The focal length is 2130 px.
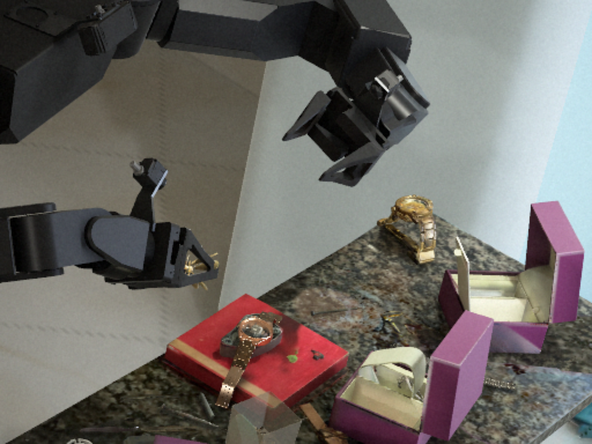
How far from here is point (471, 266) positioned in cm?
283.8

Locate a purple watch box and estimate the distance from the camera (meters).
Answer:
[520,311], 2.729 meters

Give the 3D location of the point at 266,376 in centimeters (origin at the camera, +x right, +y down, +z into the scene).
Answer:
(-3.5, 18.3, 252.5)

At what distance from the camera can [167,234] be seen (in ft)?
7.61

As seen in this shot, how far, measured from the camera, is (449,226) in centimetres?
291.1

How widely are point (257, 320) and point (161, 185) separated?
27.2 centimetres

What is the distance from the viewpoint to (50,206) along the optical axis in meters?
2.24

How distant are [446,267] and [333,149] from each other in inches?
10.78

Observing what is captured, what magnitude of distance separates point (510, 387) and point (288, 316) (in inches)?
11.46

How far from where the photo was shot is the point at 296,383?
252.4 cm

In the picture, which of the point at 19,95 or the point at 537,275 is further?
the point at 537,275

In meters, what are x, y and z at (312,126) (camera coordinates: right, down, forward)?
(0.021, -0.119, 2.663)

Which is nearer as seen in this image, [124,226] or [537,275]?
[124,226]

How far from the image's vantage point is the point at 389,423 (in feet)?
8.06

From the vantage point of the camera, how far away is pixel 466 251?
112.85 inches

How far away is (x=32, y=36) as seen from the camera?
2.61 metres

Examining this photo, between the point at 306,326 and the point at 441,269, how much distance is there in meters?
0.25

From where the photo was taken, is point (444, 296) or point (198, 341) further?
point (444, 296)

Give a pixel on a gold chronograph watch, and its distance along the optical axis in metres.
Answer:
(402, 209), 2.798 metres
